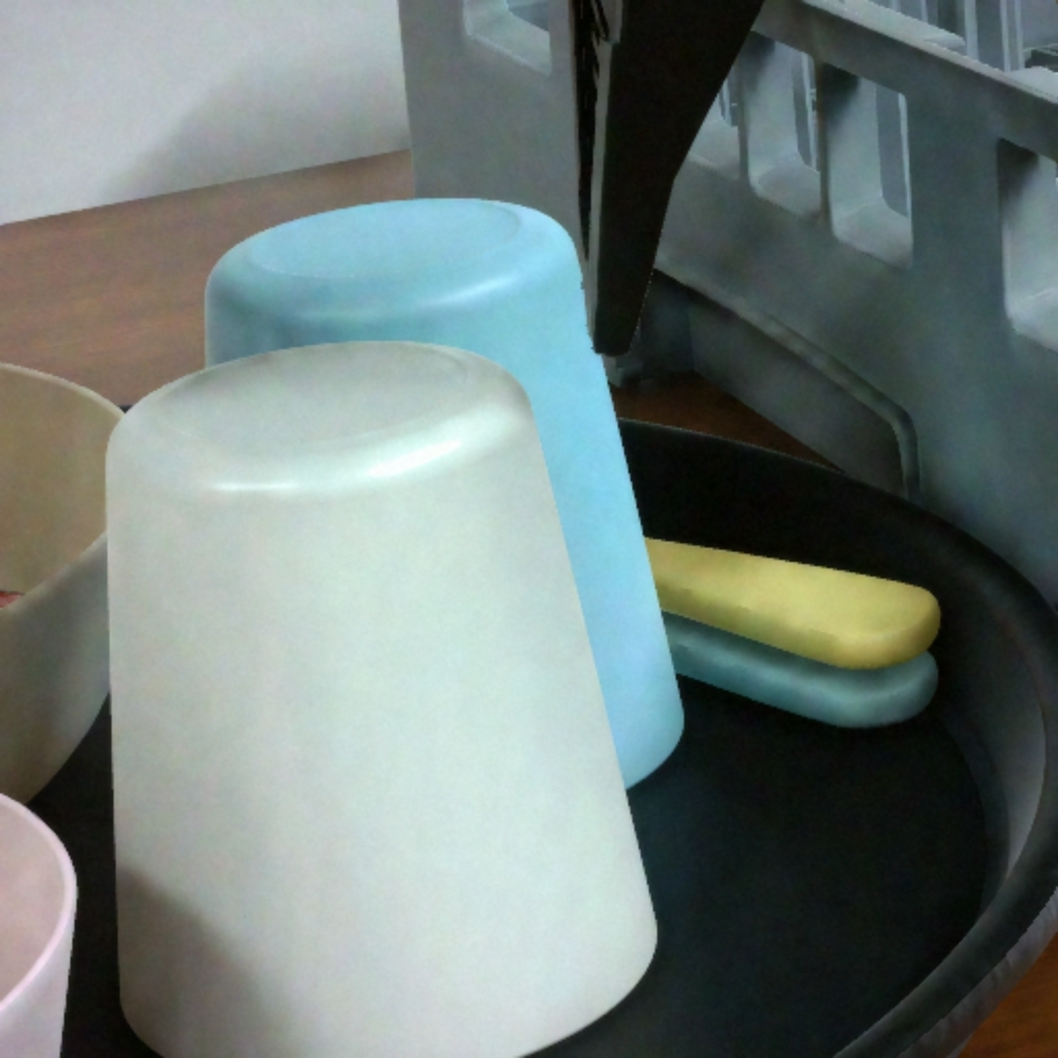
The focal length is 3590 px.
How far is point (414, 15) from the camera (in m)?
0.861
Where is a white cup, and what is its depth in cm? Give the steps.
Pixel: (292, 775)
Opposite edges: (111, 708), (603, 694)
Apparent size = √((603 - 111)² + (708 - 694)²) = 492 px
Real size ≈ 6.6 cm
Distance from the camera = focal length · real size / apparent size = 3590 · 6.6 / 492 = 48.2 cm
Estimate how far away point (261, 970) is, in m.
0.473
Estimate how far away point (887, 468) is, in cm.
67.1
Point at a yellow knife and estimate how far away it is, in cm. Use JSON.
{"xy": [819, 629], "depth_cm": 57.4}
